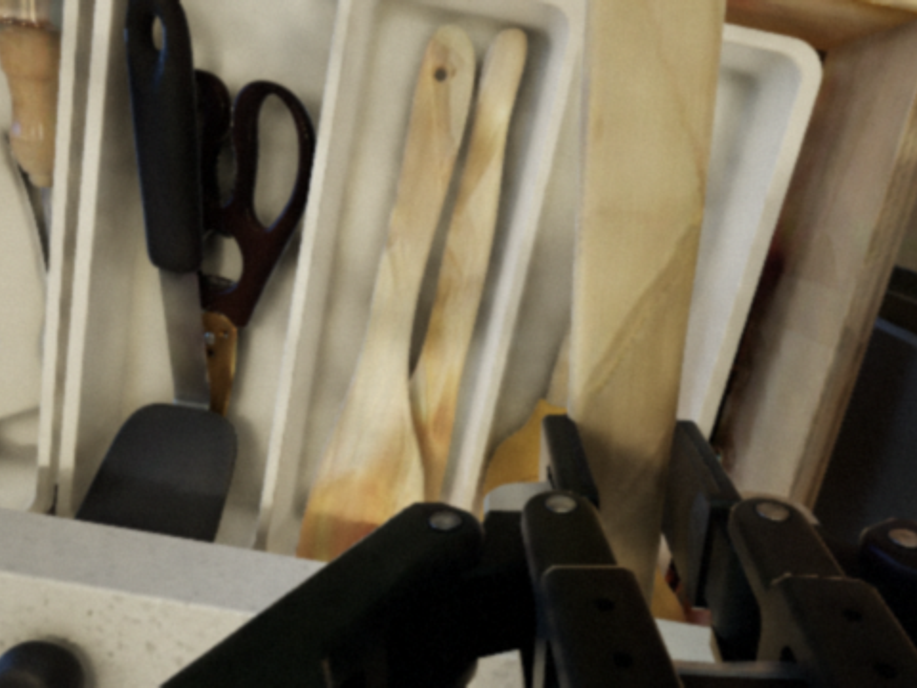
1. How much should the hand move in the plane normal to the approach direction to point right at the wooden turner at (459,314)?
0.039 m to the left, 0.027 m down
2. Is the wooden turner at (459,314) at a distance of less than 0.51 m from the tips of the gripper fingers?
yes
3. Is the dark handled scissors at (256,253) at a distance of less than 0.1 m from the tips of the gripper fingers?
no
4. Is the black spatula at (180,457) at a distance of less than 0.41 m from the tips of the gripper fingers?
yes
